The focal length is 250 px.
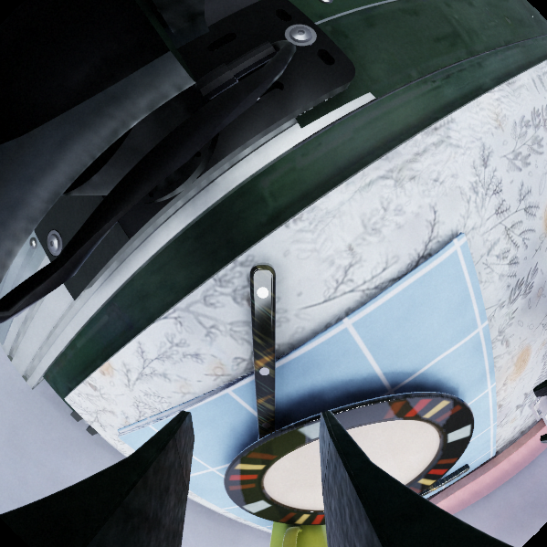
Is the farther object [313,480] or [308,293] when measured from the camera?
[313,480]

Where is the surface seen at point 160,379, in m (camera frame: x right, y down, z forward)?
(-0.077, 0.072, 0.152)

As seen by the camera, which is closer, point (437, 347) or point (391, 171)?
point (391, 171)

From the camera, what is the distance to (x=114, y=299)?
0.149 m

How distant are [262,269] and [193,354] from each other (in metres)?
0.074

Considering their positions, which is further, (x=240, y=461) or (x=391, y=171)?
(x=240, y=461)

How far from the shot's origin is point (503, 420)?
179mm

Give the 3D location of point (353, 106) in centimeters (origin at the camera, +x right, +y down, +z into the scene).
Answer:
(4.3, -9.0, 11.2)

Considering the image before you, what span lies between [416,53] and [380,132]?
6.8 centimetres

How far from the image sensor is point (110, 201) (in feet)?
0.140

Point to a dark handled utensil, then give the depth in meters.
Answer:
(263, 272), 0.116 meters

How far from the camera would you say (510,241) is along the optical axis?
123mm

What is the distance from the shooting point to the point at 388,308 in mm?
129

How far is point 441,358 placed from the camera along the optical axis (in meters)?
0.140

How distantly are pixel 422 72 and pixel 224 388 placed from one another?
0.236m

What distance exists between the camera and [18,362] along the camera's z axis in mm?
168

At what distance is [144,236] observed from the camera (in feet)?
0.463

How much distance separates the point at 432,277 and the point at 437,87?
0.124 m
